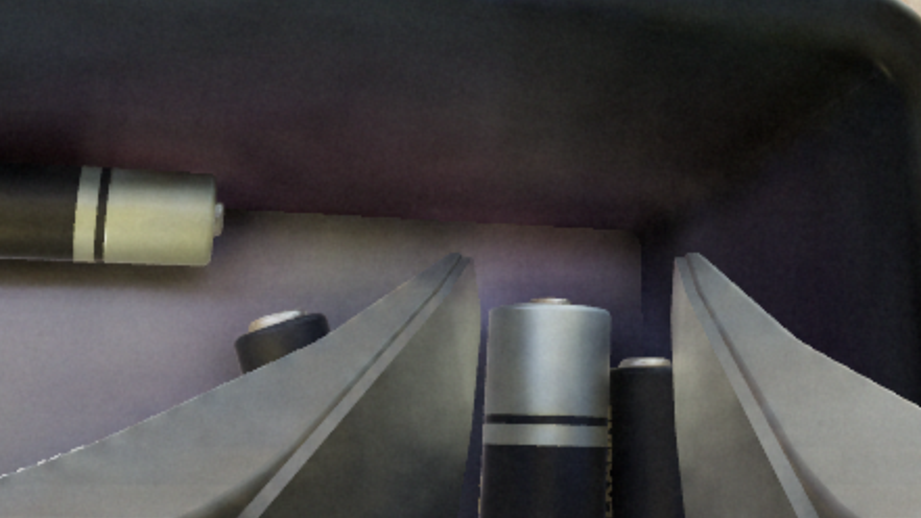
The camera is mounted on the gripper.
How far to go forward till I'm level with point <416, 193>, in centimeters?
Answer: I'd say 1.3cm.
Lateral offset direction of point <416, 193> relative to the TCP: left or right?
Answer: Left, judging by the image.
